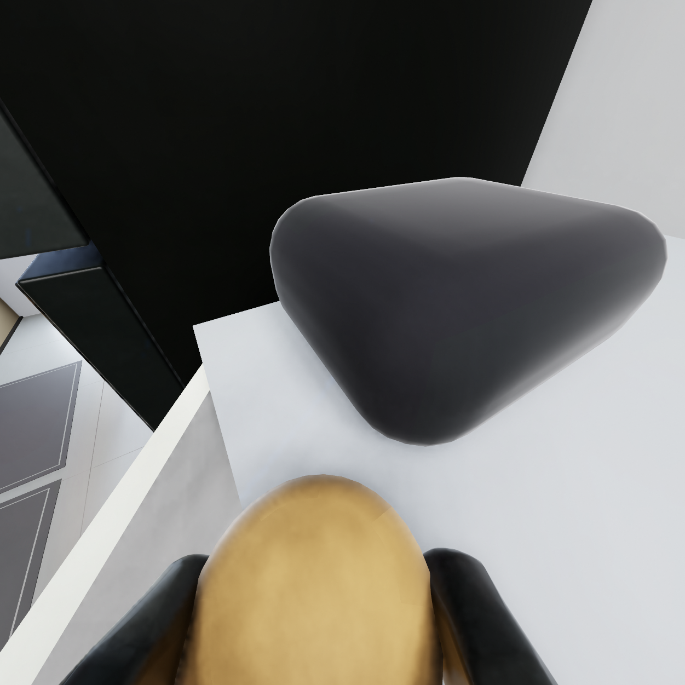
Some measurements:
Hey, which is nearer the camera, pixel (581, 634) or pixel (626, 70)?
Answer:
pixel (581, 634)
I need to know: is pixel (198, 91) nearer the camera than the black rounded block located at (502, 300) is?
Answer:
no
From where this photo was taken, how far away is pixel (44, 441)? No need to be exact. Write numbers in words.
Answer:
one hundred twenty-six centimetres
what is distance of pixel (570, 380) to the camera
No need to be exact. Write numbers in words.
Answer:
sixteen centimetres
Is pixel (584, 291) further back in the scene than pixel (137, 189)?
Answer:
no
